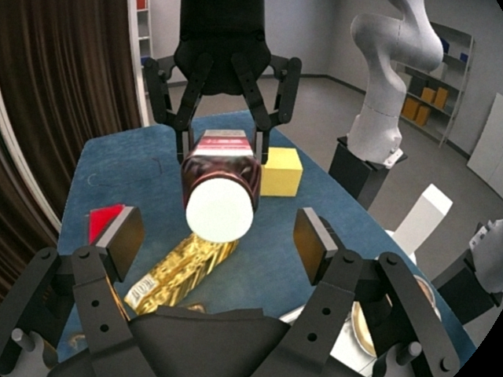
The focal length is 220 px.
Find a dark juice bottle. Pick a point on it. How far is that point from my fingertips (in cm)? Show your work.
Where the fingertips would meet: at (217, 218), depth ≈ 11.7 cm
Dark juice bottle: at (200, 163), depth ≈ 13.7 cm
Ahead = object depth − fingertip depth = 13.7 − 11.7 = 2.0 cm
Right of the fingertips ≈ -1.2 cm
Down from the fingertips ≈ -3.0 cm
Straight-line distance = √(ahead² + right² + down²) = √(2.0² + (-1.2)² + (-3.0)²) = 3.8 cm
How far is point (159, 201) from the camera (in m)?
0.394
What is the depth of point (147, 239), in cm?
32.2
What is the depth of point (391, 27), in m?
0.327
